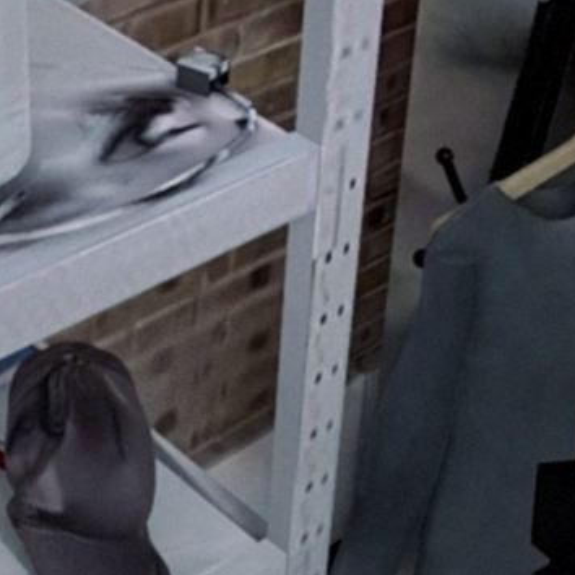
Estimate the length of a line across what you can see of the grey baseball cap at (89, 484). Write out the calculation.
True size ≈ 12.2 cm
Endpoints: (13, 495), (155, 476)
Apparent size = √((155 - 13)² + (495 - 476)²) = 143 px
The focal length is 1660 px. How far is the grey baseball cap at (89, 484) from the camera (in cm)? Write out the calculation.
Distance from the camera = focal length · true size / apparent size = 1660 · 12.2 / 143 = 141.6 cm
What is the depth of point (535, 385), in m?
1.718
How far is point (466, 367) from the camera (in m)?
1.690
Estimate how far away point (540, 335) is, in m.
1.682
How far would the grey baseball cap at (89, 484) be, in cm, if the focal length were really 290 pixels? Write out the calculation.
Distance from the camera = focal length · true size / apparent size = 290 · 12.2 / 143 = 24.7 cm
